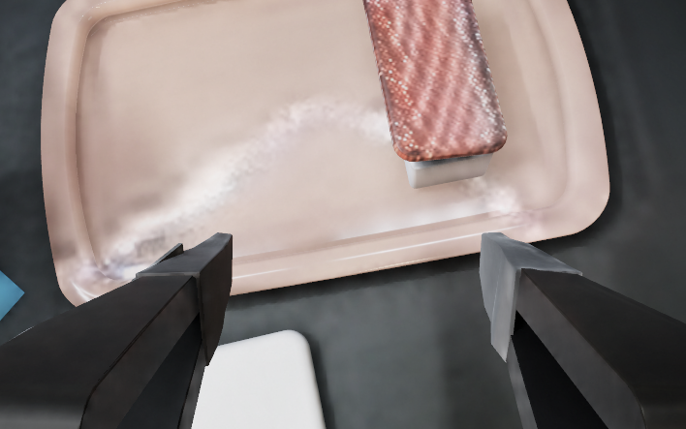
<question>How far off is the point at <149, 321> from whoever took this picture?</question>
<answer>3.9 inches.</answer>
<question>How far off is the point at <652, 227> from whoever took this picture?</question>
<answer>9.4 inches.</answer>
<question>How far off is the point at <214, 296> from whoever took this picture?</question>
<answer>5.3 inches.</answer>
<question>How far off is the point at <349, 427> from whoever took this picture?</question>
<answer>9.0 inches.</answer>
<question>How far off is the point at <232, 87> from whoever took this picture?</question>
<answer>10.5 inches.</answer>
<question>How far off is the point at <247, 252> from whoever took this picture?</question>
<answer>9.7 inches.</answer>
